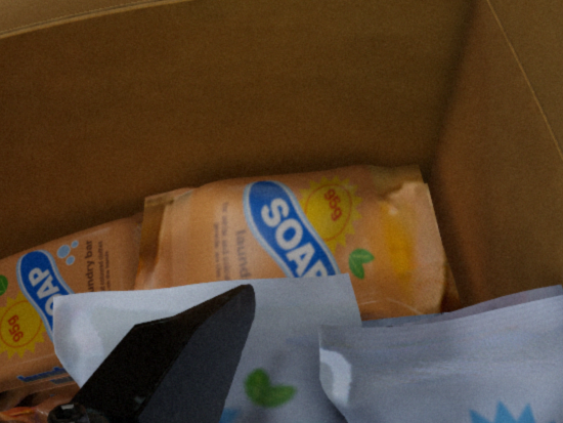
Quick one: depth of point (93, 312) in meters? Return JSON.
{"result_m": 0.180}
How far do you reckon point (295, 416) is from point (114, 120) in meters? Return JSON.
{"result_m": 0.152}
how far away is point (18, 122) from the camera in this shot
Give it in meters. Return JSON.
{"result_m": 0.234}
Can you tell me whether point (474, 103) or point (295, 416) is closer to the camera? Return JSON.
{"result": "point (295, 416)"}
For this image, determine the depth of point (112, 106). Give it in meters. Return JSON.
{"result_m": 0.236}
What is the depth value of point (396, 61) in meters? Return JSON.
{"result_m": 0.231}
